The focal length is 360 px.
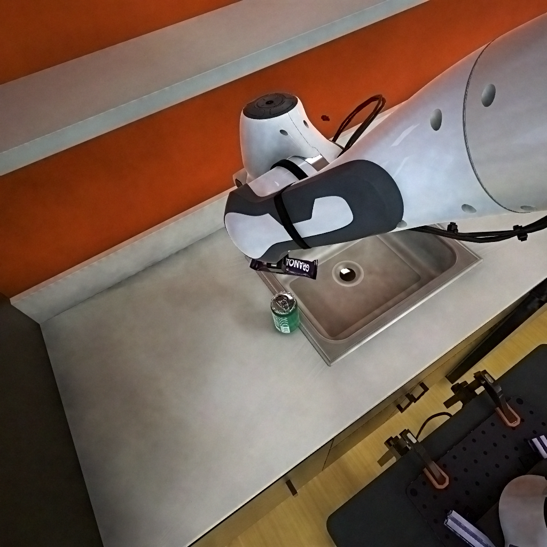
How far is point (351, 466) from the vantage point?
1.428 metres

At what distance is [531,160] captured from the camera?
0.187 metres

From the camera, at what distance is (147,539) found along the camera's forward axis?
63.7 centimetres

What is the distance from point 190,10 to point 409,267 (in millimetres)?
799

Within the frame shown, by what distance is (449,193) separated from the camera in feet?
0.779

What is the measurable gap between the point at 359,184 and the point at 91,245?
29.80 inches

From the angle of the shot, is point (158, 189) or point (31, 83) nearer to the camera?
point (31, 83)

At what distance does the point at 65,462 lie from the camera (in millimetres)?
669

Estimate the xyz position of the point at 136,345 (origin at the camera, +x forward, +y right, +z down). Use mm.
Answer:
(843, -319, 168)

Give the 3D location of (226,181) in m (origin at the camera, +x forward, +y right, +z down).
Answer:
(0.935, -0.122, -0.236)

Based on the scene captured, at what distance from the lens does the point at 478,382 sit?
2.420 feet

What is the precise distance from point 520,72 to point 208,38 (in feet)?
1.719

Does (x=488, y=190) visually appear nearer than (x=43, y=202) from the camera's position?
Yes

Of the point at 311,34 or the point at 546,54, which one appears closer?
the point at 546,54

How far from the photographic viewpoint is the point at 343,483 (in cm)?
139.9

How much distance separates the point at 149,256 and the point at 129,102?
1.691 feet

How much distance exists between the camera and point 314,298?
1.003 m

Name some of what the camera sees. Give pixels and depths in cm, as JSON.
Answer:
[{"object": "purple snack bar", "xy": [310, 268], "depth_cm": 72.2}, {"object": "green soda can", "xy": [282, 301], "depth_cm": 76.0}]
